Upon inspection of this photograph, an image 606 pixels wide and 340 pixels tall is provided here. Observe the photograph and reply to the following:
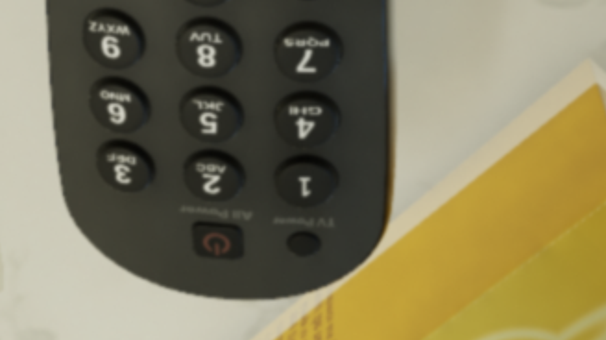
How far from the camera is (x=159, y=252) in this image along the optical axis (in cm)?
19.2

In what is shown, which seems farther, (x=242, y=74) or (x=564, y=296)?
(x=564, y=296)

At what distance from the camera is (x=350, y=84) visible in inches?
6.74

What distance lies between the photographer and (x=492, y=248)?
8.18 inches

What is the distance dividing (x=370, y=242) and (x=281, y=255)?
1.3cm

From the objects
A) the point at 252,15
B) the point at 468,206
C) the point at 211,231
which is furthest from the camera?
the point at 468,206

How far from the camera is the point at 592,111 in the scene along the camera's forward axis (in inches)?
8.24

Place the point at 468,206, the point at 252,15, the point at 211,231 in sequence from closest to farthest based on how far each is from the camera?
the point at 252,15, the point at 211,231, the point at 468,206

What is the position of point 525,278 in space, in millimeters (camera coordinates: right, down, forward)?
(34, 17, 200)

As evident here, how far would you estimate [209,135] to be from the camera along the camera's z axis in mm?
175

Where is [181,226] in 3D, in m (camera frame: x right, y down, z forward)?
(-0.018, 0.008, 0.188)

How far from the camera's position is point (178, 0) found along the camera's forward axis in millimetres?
166

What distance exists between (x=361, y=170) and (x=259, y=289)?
0.090ft

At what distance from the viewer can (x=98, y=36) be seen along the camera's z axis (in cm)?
16.9

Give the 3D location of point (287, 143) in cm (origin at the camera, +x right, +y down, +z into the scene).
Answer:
(-0.2, -0.4, 17.4)

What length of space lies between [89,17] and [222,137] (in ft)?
0.079

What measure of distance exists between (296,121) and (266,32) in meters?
0.013

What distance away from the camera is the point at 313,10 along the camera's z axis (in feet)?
0.540

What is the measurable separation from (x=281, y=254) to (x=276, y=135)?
0.85 inches

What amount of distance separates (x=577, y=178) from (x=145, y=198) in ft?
0.220

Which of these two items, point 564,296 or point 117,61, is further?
point 564,296

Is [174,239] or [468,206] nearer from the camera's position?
[174,239]

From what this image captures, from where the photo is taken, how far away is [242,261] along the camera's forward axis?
0.191 meters
